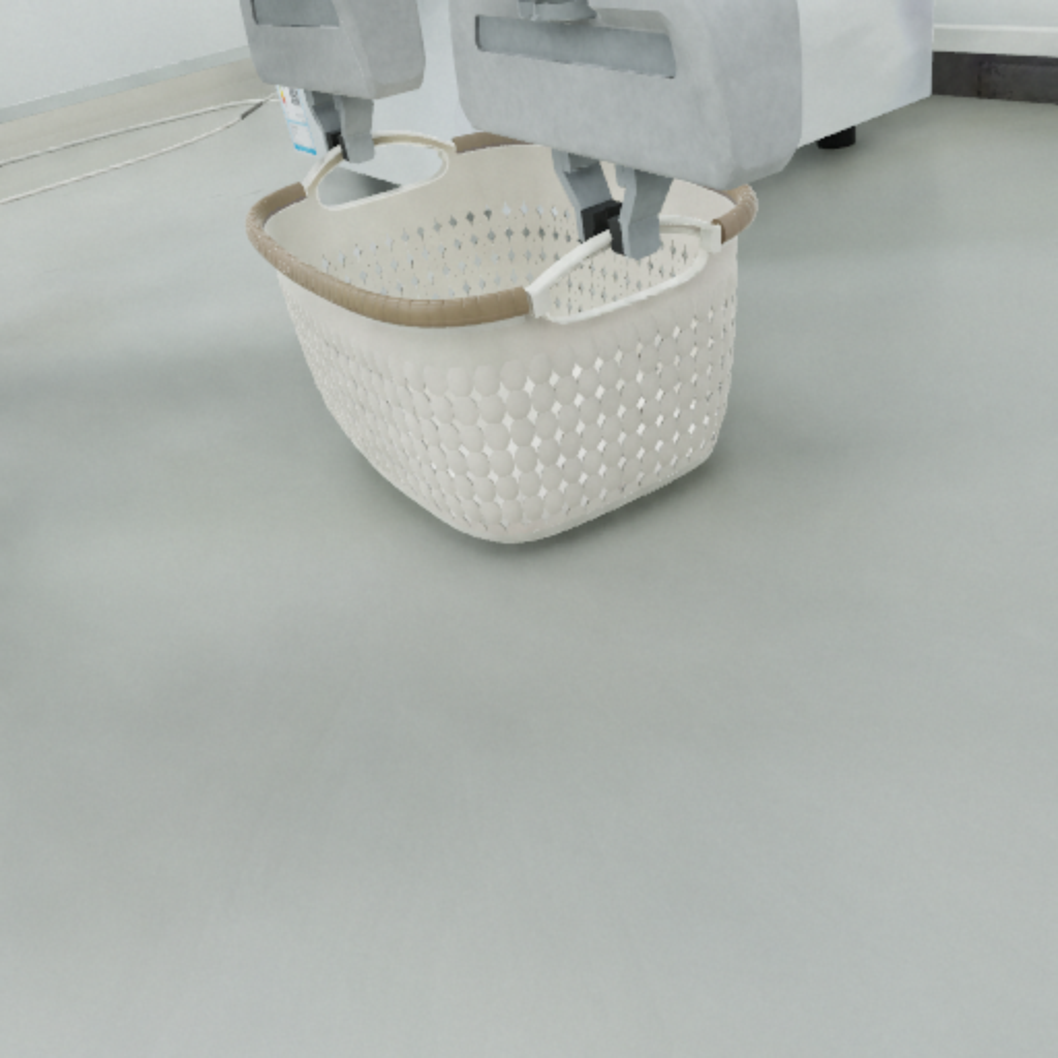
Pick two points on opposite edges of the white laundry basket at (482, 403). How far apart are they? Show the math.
Physical size ~ 25.7 cm
Opposite edges: (287, 302), (731, 376)
Apparent size = sqrt((731 - 287)**2 + (376 - 302)**2) = 450 px
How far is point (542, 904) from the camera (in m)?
0.404
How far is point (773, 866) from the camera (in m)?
0.400
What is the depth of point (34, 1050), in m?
0.387
